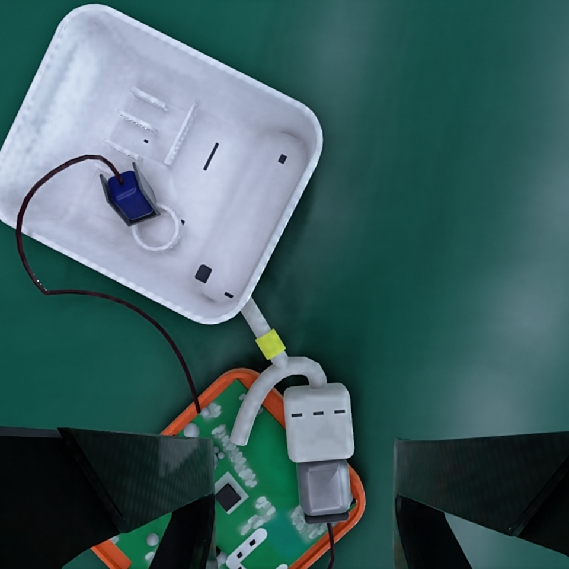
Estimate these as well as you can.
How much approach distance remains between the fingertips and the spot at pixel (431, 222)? 62 millimeters.
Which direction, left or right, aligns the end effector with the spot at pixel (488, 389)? Right.
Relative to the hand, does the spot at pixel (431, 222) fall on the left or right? Right.
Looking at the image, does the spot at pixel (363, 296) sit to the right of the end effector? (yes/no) Yes.
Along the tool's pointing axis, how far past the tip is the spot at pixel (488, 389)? 62 millimeters.
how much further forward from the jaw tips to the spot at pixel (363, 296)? 63 millimeters.
